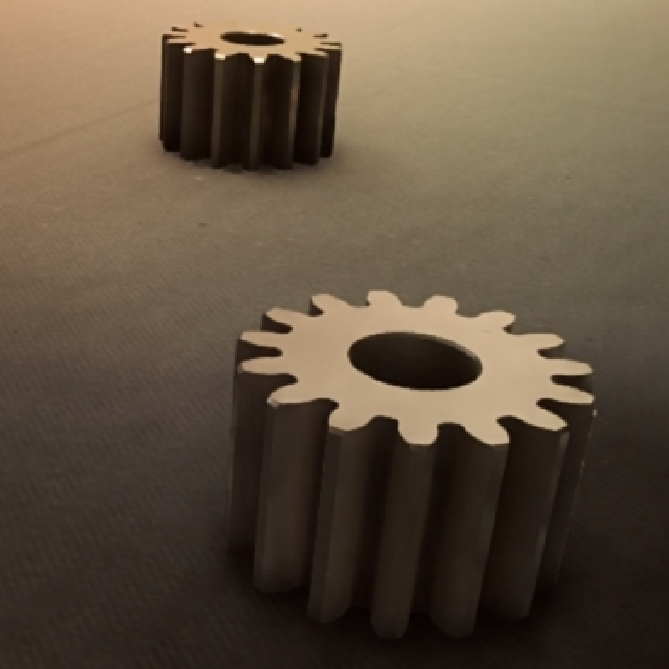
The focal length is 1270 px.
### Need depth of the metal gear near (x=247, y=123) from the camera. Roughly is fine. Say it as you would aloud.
Twenty-nine centimetres.

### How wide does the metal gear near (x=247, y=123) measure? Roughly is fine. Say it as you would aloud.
Four centimetres.

